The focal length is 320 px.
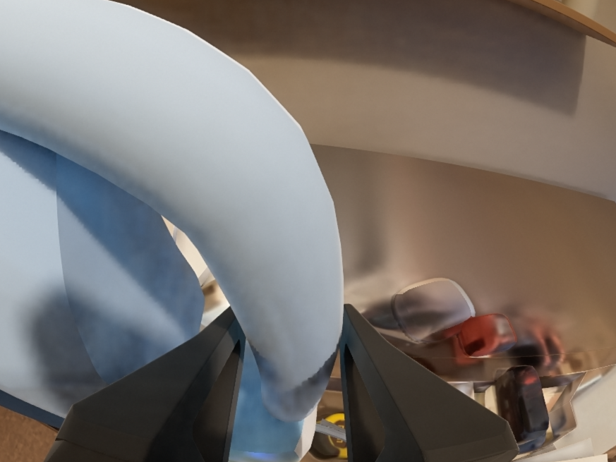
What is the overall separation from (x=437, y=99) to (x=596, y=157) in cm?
71.1

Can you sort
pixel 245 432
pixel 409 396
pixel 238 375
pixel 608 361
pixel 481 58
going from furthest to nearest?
pixel 481 58 → pixel 608 361 → pixel 245 432 → pixel 238 375 → pixel 409 396

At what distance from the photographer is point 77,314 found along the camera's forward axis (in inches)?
2.39

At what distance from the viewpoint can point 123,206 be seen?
0.08 m

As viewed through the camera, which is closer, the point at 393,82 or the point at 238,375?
the point at 238,375

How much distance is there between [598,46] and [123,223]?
1223 mm

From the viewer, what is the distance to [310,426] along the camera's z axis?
0.15 m

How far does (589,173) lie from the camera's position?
0.90 meters

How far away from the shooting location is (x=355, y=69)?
0.81 metres

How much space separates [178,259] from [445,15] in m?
0.90

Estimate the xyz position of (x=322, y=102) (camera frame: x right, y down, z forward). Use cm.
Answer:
(4.3, -37.3, 89.3)

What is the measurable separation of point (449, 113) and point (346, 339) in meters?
0.95

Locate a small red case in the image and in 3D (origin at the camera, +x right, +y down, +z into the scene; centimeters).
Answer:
(487, 329), at (30.5, 16.9, 47.7)

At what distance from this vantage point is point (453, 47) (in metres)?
0.73

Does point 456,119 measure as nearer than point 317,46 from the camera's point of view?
No

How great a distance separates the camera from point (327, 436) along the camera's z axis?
1.288ft

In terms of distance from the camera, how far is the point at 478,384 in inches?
17.23

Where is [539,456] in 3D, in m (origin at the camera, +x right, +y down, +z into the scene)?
(0.256, 0.248, 0.231)
